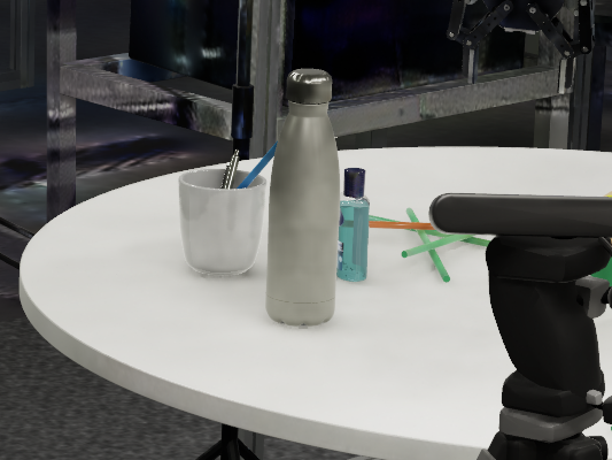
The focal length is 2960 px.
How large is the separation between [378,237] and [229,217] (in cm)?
26.6

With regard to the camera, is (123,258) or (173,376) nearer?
(173,376)

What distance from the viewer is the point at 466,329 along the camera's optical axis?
2.96 meters

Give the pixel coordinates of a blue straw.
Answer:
(266, 159)

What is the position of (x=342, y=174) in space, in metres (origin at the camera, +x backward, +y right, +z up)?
(-3.575, 0.044, 0.067)

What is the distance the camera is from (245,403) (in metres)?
2.70

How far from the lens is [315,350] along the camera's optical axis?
287.0cm

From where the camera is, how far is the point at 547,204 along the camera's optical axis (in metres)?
2.15

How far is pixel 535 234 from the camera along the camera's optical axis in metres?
2.15

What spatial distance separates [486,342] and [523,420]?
28.70 inches

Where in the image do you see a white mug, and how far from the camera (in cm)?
[210, 231], 308.6 cm

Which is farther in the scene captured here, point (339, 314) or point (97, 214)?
point (97, 214)

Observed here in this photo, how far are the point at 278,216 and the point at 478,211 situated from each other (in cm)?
78.4

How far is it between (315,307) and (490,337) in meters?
0.18

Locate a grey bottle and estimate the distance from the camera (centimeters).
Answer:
(311, 158), 289.8 centimeters

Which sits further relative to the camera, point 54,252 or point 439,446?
point 54,252

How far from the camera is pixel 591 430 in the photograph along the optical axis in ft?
8.74

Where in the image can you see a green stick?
[436, 245]

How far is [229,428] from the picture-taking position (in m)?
3.97

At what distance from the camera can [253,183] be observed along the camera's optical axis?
10.323 feet

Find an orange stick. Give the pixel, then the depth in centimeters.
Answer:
[419, 225], 327.2 centimeters

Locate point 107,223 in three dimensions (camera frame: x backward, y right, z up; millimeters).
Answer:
(-3303, -221, 7)
